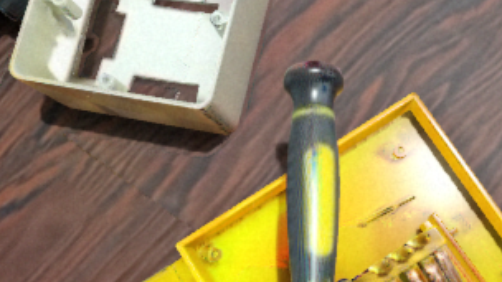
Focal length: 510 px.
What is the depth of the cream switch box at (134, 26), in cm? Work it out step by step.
True size ≈ 8.7 cm
Edges: (26, 8), (257, 48)
Size in the image = √((257 − 26)² + (48 − 8)²) = 234 px
Depth = focal length × true size ÷ size in the image = 510 × 8.7 ÷ 234 = 19.0 cm
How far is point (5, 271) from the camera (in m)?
0.210
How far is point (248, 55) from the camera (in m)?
0.200
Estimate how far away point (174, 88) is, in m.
0.213
